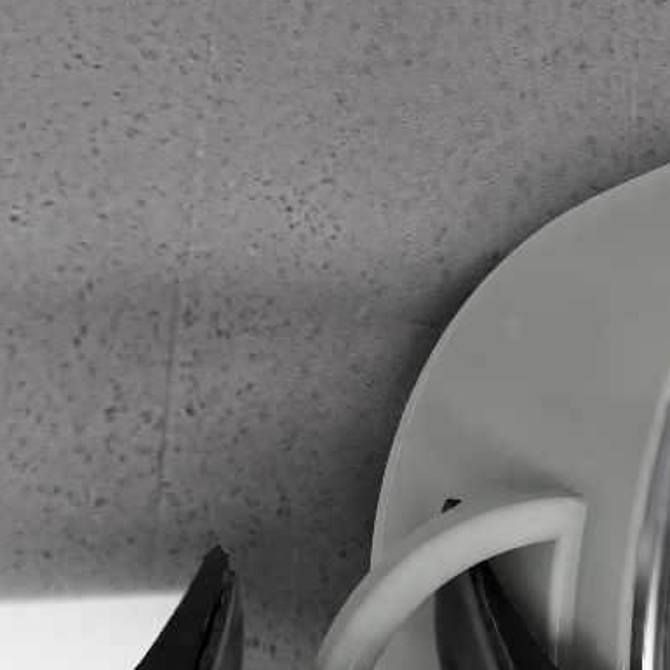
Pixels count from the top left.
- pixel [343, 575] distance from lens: 22.5 cm.
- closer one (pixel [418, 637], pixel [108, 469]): Pixel [418, 637].
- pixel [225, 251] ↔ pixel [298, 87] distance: 6.1 cm.
